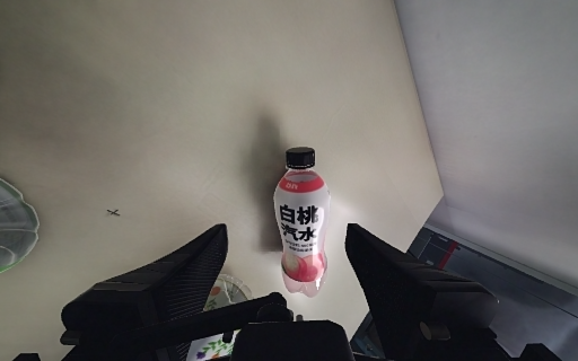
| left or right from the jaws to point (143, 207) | left |
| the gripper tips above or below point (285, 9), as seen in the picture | below |
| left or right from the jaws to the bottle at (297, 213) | right |
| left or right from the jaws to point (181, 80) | left |
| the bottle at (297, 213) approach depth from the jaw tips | 5.2 cm |
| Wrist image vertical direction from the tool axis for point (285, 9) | up |
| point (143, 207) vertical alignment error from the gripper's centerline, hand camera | 0.4 cm up |
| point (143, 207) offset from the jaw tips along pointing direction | 3.6 cm |
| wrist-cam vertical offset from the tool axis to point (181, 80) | 11.0 cm up |
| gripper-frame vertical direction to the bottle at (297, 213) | down |
